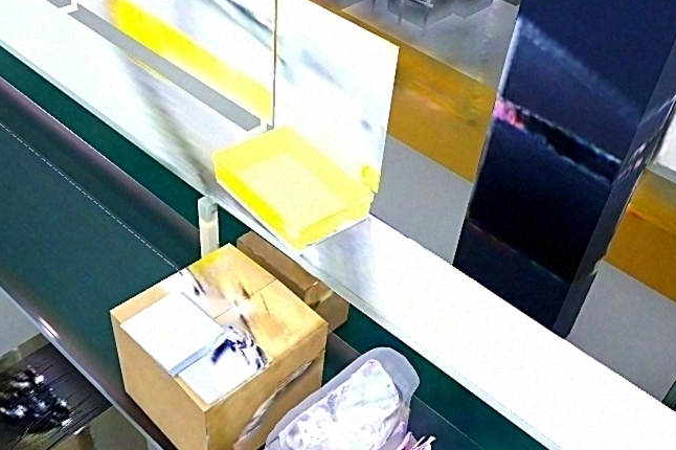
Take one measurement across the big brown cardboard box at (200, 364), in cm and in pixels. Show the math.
Real size ≈ 53.9 cm
Endpoints: (146, 414), (286, 287)
Size in the image = √((286 − 146)² + (414 − 287)²) = 189 px
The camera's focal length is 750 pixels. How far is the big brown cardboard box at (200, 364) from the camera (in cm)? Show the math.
Depth = focal length × real size / size in the image = 750 × 53.9 / 189 = 213.9 cm
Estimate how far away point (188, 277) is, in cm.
208.2
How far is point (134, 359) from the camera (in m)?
2.010
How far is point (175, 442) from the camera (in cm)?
208.8
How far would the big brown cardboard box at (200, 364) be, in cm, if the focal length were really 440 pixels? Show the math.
Depth = focal length × real size / size in the image = 440 × 53.9 / 189 = 125.5 cm
